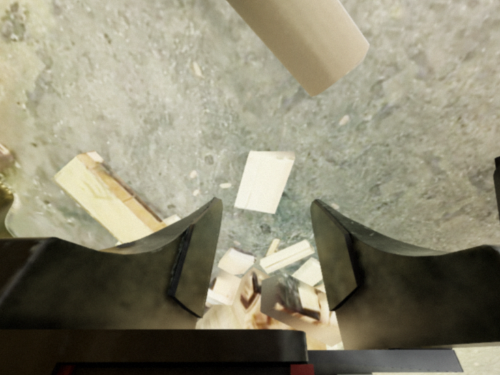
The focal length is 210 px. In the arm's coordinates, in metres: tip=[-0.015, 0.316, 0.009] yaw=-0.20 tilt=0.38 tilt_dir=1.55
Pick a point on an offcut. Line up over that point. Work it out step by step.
Offcut: at (278, 165)
Where the gripper would land: (267, 184)
Gap right in the picture ≈ 0.008 m
Gap up in the picture ≈ 0.016 m
Picture right, in the arm's axes = (cos(yaw), sin(yaw)) = (cos(-0.20), sin(-0.20)) = (0.980, -0.199)
Picture up, in the arm's axes = (-sin(yaw), cos(yaw)) = (0.199, 0.980)
Move = gap right × picture right + gap up × picture up = 0.008 × (0.980, -0.199) + 0.016 × (0.199, 0.980) = (0.011, 0.014) m
Target = tip + move = (-0.015, 0.316) + (0.011, 0.014) = (-0.004, 0.330) m
Distance to move = √(0.011² + 0.014²) = 0.018 m
Lined up already (within 0.02 m)? 0.018 < 0.02, so yes
